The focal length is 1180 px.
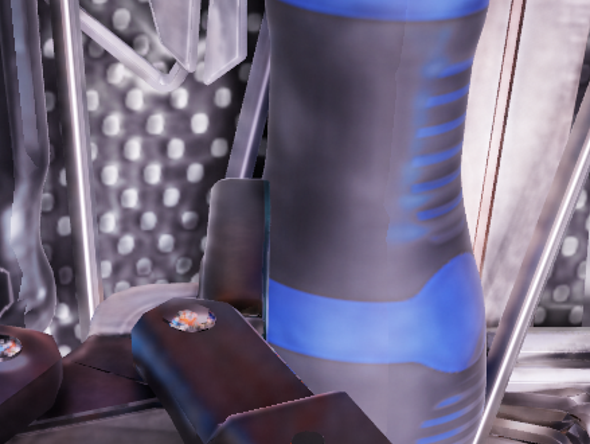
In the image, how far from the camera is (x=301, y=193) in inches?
6.95

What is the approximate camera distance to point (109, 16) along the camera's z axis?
0.647 ft

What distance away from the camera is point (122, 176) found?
0.209 m

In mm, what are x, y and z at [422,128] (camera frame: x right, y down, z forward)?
(18, -13, 171)

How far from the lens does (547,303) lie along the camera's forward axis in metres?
0.222

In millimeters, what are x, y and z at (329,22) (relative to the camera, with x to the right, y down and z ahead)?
(5, -27, 162)

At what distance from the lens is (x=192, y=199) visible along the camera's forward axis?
0.211 metres

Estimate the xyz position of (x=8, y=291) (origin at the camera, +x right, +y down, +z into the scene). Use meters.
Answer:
(-0.048, 0.012, 0.197)

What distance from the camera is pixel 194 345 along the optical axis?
112 mm

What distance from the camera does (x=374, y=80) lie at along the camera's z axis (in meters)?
0.166

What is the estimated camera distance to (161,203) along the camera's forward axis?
211 mm

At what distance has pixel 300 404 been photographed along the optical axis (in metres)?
0.096
